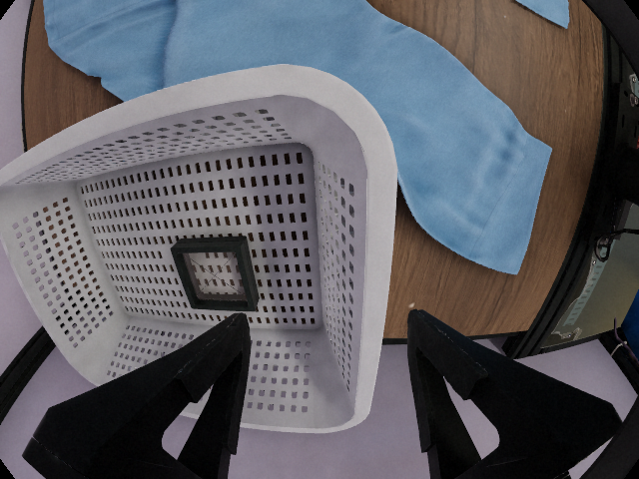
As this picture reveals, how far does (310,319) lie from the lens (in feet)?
0.88

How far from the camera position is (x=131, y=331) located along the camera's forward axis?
0.27m

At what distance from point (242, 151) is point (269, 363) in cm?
20.0

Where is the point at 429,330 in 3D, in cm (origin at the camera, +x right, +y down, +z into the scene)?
(3.4, 2.8, 7.4)

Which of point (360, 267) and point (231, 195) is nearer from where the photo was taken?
point (360, 267)

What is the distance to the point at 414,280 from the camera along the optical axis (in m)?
0.25

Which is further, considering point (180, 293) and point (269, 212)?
point (180, 293)

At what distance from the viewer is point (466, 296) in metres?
0.25

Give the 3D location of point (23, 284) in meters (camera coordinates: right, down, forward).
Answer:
(-0.302, 0.046, 0.148)

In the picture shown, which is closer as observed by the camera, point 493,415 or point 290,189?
point 493,415

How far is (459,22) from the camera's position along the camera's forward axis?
0.464 feet

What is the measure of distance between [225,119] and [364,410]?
0.21 metres

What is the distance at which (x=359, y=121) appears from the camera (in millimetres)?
90

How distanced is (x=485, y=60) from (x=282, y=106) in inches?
7.26

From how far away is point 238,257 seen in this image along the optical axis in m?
0.21

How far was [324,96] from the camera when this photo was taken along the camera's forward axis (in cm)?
8.6

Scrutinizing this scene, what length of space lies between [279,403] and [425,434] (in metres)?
0.18
